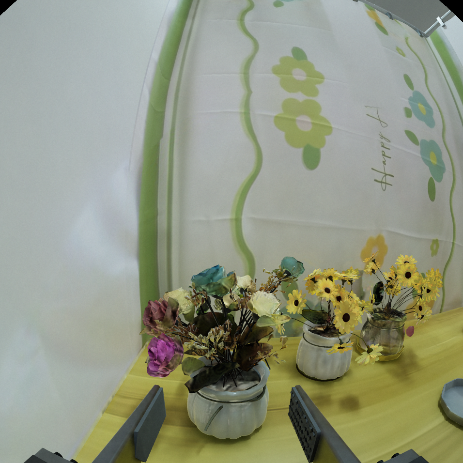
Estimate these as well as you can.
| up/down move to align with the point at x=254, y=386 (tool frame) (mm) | down 25 |
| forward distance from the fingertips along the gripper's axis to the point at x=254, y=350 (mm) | 85 |
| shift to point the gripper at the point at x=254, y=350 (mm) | right 26, up 8 |
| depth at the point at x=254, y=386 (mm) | 188 |
